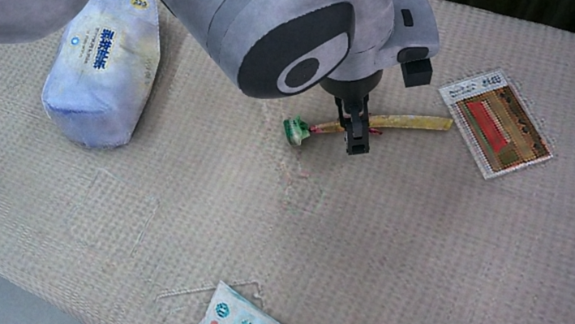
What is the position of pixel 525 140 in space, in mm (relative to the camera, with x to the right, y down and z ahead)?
(302, -27, 668)

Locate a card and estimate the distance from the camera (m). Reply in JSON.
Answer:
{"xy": [501, 125], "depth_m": 0.680}

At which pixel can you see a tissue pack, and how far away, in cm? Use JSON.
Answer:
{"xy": [118, 67], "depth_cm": 70.3}

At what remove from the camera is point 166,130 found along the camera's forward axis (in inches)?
29.07

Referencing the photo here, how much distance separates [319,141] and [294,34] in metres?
0.327

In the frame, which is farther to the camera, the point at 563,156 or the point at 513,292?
the point at 563,156

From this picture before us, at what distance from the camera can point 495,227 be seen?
0.632 m

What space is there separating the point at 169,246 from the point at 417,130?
36.1cm

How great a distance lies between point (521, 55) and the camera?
71.9 cm

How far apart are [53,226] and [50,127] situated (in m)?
0.160

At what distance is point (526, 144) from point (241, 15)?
446mm

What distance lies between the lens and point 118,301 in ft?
2.129

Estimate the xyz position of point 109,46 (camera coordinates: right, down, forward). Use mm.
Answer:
(-245, -158, 697)

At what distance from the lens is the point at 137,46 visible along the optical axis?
2.373ft

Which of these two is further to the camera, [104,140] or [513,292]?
[104,140]

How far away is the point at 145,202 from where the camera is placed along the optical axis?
698 millimetres

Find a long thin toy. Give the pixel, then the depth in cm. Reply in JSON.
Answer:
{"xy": [420, 120], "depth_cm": 69.1}

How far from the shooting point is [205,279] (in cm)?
64.7

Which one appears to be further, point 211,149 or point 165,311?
point 211,149

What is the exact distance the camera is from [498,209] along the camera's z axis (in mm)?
640
